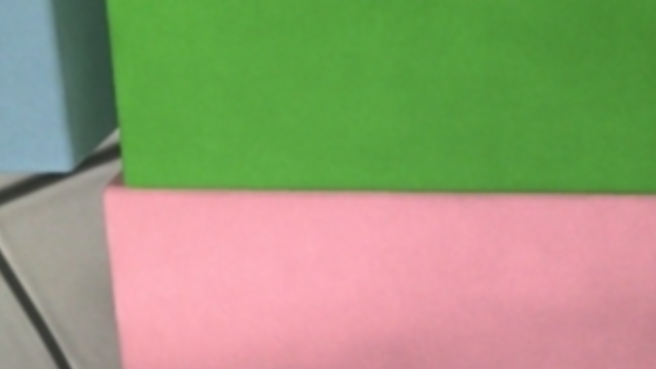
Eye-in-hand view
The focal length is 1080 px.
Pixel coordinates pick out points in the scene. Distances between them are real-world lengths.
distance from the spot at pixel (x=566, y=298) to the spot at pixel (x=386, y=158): 0.9 in
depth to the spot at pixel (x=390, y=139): 4.2 in
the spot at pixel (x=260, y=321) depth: 4.5 in
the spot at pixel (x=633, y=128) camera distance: 4.1 in
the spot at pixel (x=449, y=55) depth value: 4.1 in
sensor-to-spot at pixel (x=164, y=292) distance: 4.5 in
